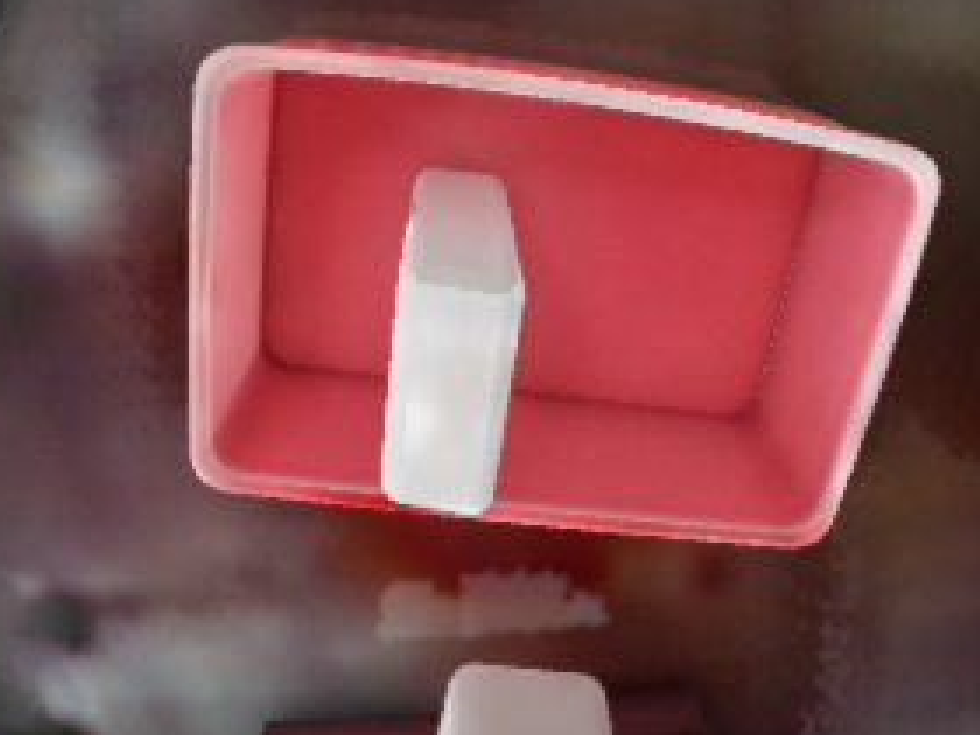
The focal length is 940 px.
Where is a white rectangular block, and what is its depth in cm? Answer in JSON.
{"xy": [460, 432], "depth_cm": 16.8}
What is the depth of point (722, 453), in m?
0.236
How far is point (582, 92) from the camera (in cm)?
16.0
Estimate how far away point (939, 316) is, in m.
0.239
